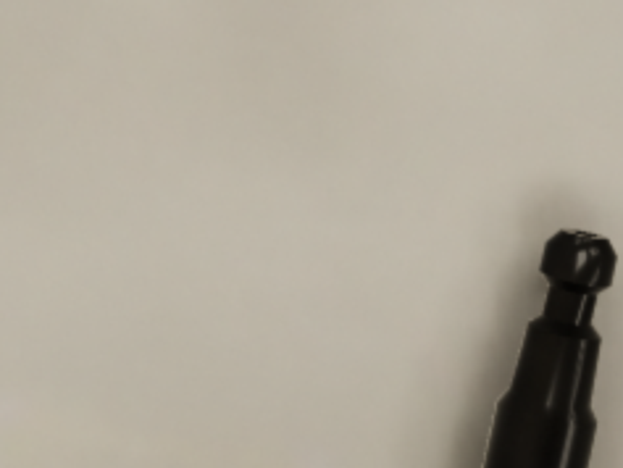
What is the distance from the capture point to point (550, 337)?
15.4cm

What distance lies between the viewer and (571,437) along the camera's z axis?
15.4cm

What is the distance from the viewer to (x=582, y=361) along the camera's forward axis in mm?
154

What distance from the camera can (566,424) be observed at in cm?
15.3

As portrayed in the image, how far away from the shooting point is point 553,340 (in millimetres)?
154

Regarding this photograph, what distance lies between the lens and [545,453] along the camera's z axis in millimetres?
154

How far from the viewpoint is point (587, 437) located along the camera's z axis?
155 mm

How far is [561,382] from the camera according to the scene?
0.505 ft
